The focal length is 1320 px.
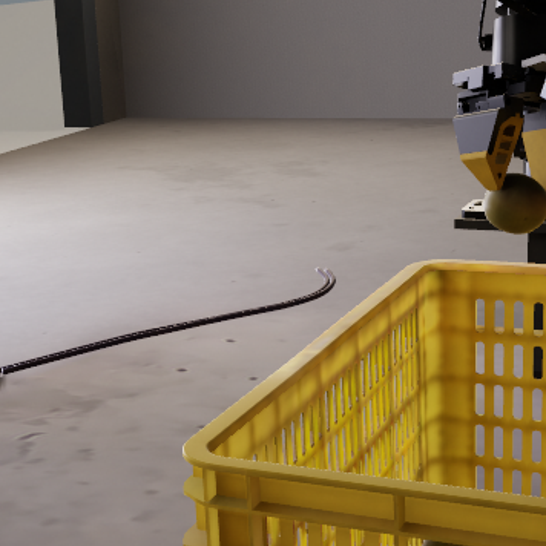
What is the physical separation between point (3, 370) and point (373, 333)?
0.865 metres

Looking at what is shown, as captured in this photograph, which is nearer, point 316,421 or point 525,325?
point 316,421

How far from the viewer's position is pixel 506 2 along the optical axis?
3.502 feet

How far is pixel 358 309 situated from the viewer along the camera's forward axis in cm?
101.6

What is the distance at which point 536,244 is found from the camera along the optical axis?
160.1cm

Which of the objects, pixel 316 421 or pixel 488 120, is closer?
pixel 316 421

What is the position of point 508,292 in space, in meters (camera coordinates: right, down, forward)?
(0.198, 0.016, 1.130)

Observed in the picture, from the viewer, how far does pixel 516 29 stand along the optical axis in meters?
1.095

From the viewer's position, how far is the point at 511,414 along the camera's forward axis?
115.4 centimetres

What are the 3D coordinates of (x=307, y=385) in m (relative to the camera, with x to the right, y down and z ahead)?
(0.023, 0.076, 0.891)

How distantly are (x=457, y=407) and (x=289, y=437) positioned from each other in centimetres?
34.3

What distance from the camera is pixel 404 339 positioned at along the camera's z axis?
3.578 ft

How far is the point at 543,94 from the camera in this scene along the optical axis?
1049mm

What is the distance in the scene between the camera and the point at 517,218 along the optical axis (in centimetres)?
109.3

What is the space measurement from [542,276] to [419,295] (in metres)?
0.102

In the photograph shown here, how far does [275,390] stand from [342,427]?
13.2cm
